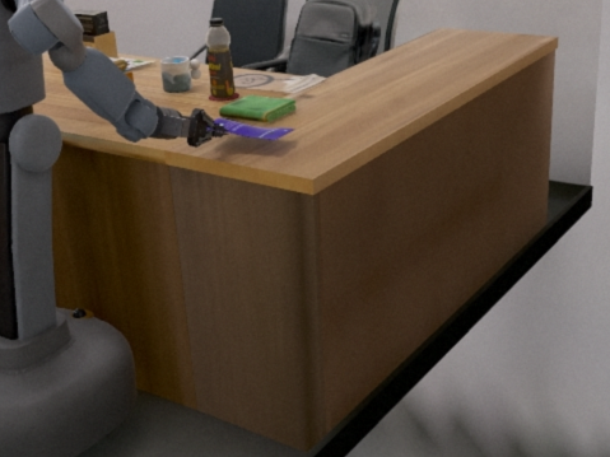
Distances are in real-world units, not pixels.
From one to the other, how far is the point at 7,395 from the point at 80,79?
0.89 m

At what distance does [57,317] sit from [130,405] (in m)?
0.31

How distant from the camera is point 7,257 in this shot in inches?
96.69

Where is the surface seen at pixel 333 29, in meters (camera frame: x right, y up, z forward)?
(0.106, 0.755, 3.684)

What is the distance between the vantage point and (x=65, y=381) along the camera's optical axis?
2483 millimetres

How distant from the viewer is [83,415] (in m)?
2.49

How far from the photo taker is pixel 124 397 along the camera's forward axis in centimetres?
262.5

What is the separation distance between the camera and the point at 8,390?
244.6 cm

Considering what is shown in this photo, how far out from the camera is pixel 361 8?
11.913ft

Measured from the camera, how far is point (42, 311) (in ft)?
8.37

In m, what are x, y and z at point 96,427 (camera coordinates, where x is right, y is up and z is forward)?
(-0.548, -0.521, 2.539)

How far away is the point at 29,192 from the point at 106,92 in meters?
0.51

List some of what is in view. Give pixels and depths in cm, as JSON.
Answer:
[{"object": "plastic bottle", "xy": [215, 54], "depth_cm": 282.2}, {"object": "mug", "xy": [171, 70], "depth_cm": 294.3}, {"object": "green folded cloth", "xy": [269, 113], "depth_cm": 263.5}]

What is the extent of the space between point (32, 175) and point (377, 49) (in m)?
1.67

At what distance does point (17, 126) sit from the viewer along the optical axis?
2369 millimetres

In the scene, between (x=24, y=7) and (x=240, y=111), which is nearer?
(x=24, y=7)

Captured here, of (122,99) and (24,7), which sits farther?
(122,99)

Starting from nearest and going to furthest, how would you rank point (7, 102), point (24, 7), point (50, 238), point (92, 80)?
point (24, 7)
point (92, 80)
point (7, 102)
point (50, 238)
